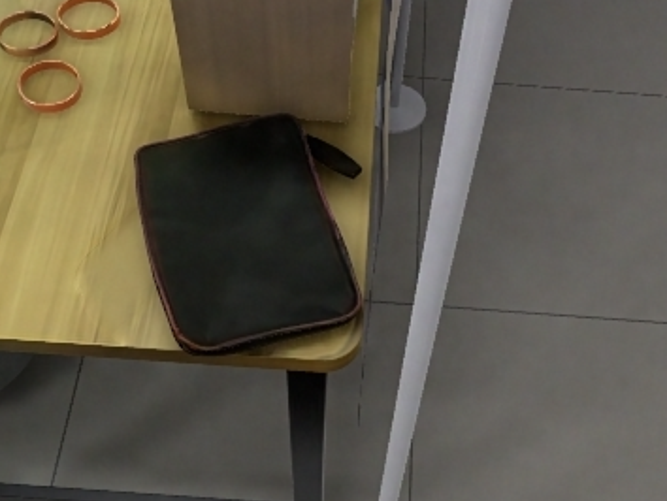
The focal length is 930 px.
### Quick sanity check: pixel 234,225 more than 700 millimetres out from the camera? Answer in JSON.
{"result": true}

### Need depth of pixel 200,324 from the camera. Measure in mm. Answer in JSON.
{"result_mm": 848}

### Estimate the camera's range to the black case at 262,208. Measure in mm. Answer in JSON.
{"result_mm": 926}

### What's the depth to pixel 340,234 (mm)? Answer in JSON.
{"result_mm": 916}

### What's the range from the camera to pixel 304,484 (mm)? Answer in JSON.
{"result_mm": 1199}

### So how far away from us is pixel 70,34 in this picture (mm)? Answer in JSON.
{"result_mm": 1086}

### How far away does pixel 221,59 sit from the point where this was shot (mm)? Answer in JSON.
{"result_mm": 960}

